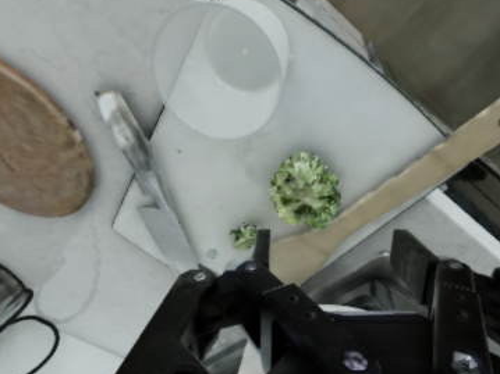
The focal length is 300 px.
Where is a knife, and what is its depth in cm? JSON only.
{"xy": [123, 125], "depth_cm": 24.0}
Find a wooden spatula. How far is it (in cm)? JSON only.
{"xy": [486, 132], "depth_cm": 20.6}
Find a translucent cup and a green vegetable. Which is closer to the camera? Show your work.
Translucent cup: at (213, 45), depth ≈ 20.4 cm
Green vegetable: at (300, 173), depth ≈ 22.7 cm
Comparison: 20.4 < 22.7
Closer: translucent cup
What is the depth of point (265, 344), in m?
0.102
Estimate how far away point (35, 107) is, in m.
0.257
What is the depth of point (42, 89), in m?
0.256
